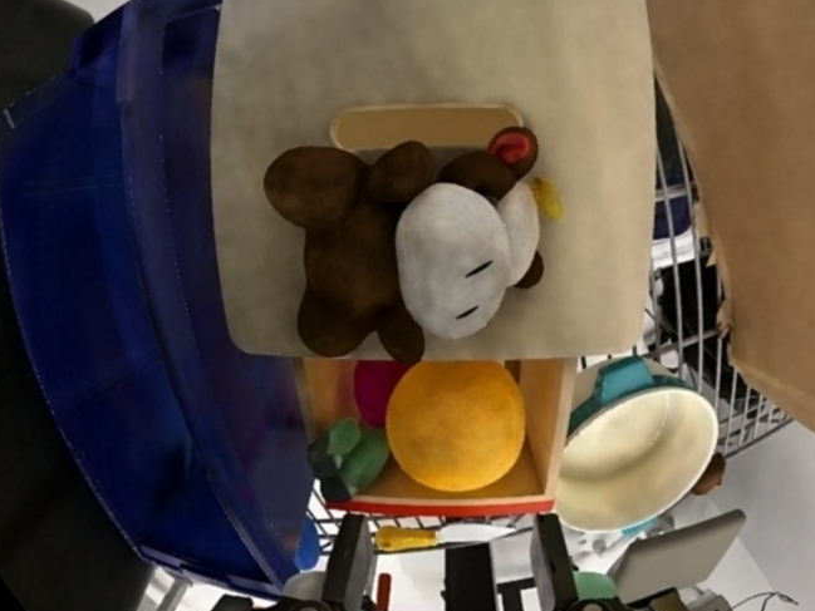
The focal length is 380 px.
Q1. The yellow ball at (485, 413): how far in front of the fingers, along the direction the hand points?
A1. approximately 1.3 in

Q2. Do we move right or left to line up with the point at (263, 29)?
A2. left

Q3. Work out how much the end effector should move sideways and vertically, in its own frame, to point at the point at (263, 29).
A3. 2.5 in to the left; 6.7 in up

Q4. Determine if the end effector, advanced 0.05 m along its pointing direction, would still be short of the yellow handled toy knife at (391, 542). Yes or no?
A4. yes

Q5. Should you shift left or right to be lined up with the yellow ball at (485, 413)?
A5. right

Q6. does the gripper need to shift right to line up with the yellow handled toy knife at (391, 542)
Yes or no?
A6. no

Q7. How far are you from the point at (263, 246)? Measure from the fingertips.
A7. approximately 4.6 in

